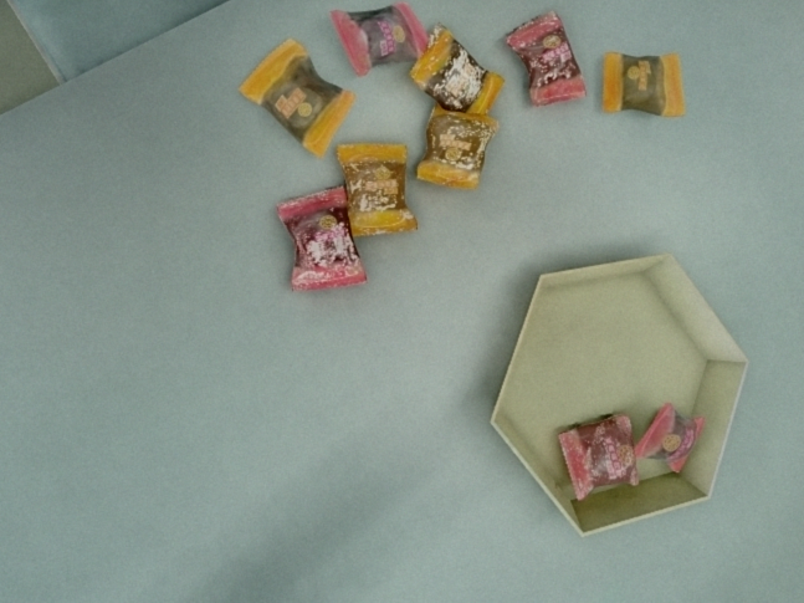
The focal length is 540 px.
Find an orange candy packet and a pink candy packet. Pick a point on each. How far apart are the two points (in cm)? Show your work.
Orange candy packet: pixel (461, 71), depth: about 41.7 cm
Pink candy packet: pixel (531, 44), depth: about 43.7 cm
Difference in the image plane: about 6.4 cm
Depth difference = 43.7 - 41.7 = 2.0 cm
Distance = sqrt(difference in the image plane^2 + depth difference^2) = sqrt(6.4^2 + 2.0^2) = 6.7 cm
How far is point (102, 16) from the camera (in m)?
0.644
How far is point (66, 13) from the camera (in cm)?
63.6
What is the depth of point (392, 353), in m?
0.418
